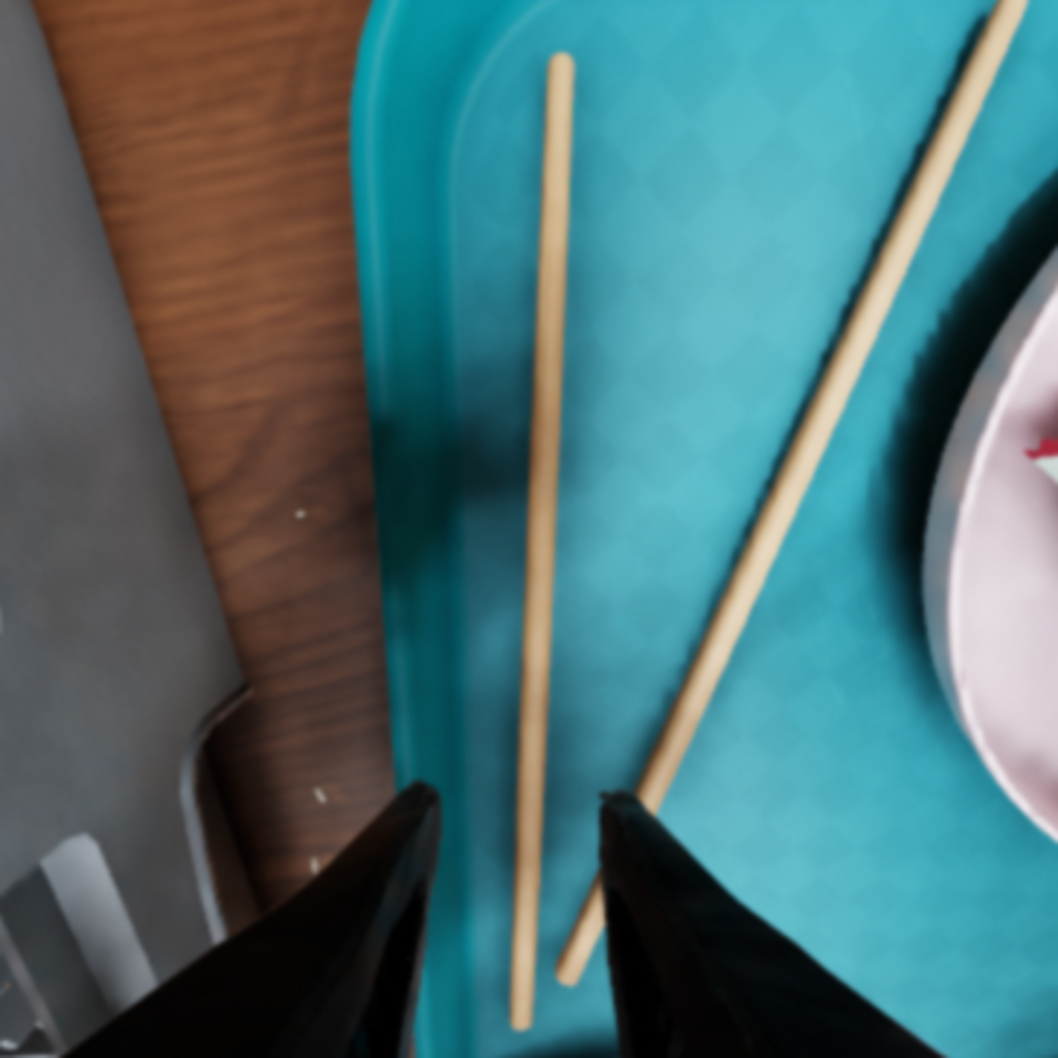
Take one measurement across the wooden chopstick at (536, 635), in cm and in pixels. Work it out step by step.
True span ≈ 23.4 cm
Opposite edges: (520, 1028), (561, 52)
Span in the image = √((561 − 520)² + (1028 − 52)²) = 977 px
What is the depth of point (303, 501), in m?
0.134
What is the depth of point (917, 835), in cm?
15.3
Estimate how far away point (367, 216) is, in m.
0.099
